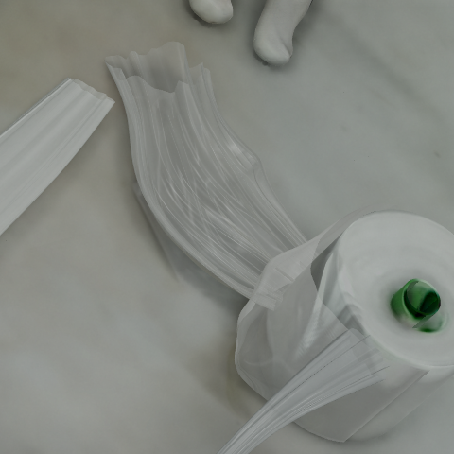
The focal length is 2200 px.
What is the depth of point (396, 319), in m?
1.494
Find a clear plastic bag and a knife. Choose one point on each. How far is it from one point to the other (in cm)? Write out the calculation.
Clear plastic bag: pixel (200, 193), depth ≈ 155.4 cm
Knife: pixel (281, 32), depth ≈ 169.9 cm
Offset in the image plane ≈ 14.4 cm
Depth offset = 169.9 - 155.4 = 14.5 cm
Straight-line distance = √(offset in the image plane² + depth offset²) = √(14.4² + 14.5²) = 20.4 cm
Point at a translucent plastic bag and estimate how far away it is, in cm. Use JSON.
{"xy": [319, 386], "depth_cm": 134.7}
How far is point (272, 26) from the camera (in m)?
1.699
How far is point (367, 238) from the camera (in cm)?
150.4
